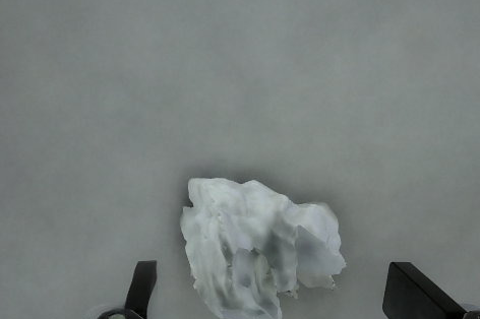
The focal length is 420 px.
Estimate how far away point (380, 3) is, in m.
0.152
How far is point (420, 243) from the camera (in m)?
0.202
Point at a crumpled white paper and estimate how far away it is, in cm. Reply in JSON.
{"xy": [221, 232], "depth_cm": 13.4}
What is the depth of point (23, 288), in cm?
21.0
